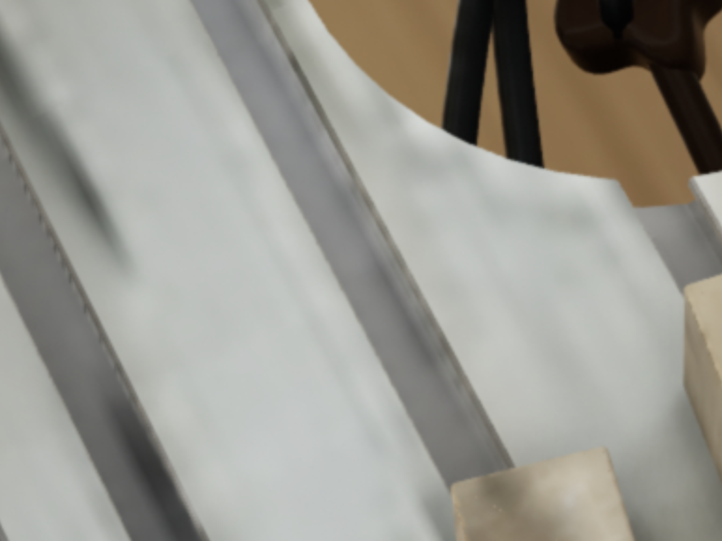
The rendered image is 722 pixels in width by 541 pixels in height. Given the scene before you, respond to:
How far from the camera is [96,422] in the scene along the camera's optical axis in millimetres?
621

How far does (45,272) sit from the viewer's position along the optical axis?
63.1cm

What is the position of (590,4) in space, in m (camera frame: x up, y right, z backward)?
(0.041, 0.035, -0.711)

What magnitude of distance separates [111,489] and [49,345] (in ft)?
0.076

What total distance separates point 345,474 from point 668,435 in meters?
0.043

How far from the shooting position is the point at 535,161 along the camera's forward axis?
0.708 m

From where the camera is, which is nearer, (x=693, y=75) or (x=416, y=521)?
(x=416, y=521)

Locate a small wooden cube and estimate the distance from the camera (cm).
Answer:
(511, 528), 57.8 cm

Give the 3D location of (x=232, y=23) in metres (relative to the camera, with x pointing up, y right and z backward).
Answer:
(0.034, -0.018, -0.647)

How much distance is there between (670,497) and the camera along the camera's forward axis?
60.2cm

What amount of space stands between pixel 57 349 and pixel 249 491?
3.8cm

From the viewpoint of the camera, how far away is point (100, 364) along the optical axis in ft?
2.050

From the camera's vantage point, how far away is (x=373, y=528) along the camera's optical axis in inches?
23.71

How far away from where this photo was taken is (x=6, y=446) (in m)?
0.610

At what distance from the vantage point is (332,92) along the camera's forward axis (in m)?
0.631

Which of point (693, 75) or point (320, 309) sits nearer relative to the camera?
point (320, 309)

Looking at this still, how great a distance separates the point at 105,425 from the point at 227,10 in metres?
0.065
